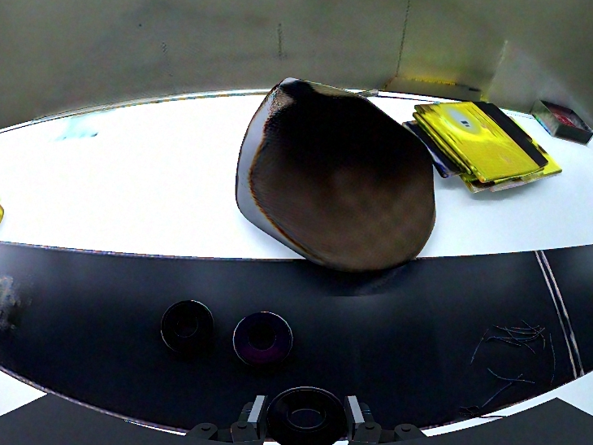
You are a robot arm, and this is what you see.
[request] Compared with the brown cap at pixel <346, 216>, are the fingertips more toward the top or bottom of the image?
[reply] The fingertips are nearer the bottom of the image than the brown cap at pixel <346, 216>.
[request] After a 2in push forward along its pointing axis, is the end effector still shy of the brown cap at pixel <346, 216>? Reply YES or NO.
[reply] YES.
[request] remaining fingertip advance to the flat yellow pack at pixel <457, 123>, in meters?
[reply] 0.21m in the pointing direction.
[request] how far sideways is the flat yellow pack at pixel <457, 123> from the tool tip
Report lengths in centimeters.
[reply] Roughly 23cm right.
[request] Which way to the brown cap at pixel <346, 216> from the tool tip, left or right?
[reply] right
